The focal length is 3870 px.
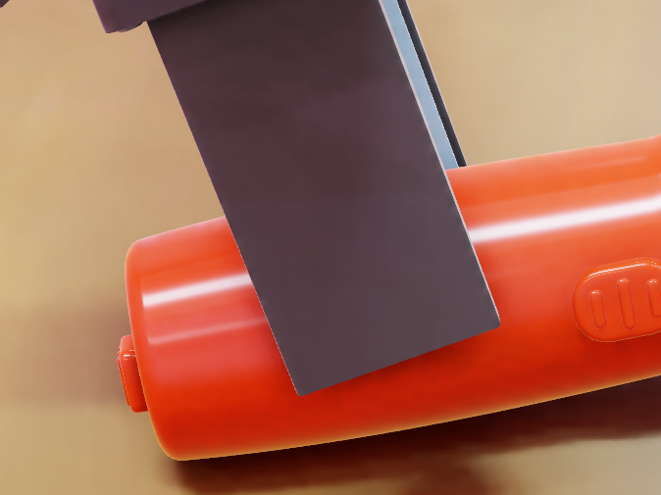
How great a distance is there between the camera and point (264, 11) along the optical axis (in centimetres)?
52.2

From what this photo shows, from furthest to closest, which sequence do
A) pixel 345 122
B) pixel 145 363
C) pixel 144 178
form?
pixel 144 178 → pixel 145 363 → pixel 345 122

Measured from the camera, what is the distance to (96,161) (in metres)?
0.665

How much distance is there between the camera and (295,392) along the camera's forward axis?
1.851ft

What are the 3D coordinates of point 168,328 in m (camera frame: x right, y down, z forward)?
(-0.024, 0.012, 0.563)

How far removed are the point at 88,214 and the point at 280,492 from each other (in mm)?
92

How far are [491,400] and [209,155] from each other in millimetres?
67

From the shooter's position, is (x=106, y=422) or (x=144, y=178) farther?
(x=144, y=178)

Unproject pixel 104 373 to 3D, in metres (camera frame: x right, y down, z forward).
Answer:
(-0.036, 0.020, 0.608)

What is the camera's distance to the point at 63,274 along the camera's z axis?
635 mm

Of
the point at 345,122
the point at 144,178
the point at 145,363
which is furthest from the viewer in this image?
the point at 144,178

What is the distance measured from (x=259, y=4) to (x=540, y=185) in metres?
0.064

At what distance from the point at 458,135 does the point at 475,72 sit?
0.85 inches

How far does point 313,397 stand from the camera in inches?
22.23

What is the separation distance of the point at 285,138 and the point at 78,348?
9.7cm

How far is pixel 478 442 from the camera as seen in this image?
0.579 metres

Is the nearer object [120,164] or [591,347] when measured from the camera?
[591,347]

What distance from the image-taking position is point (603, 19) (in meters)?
0.684

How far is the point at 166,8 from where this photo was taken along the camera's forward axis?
0.502 metres

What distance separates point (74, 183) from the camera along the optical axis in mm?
659

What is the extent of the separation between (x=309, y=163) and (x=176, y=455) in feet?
0.208

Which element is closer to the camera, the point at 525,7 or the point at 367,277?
the point at 367,277

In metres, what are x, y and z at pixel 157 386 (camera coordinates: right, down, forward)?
(-0.025, 0.020, 0.564)
